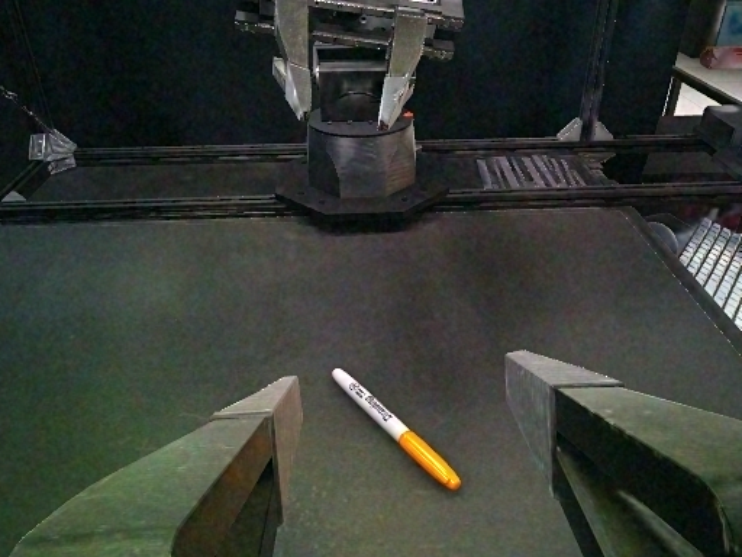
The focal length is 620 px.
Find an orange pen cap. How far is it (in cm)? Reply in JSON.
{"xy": [407, 441], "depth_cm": 41.8}
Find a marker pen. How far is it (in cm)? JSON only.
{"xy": [363, 398], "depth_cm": 45.8}
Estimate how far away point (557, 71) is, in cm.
86.0
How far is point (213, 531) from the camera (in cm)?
8.8
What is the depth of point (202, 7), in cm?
79.4
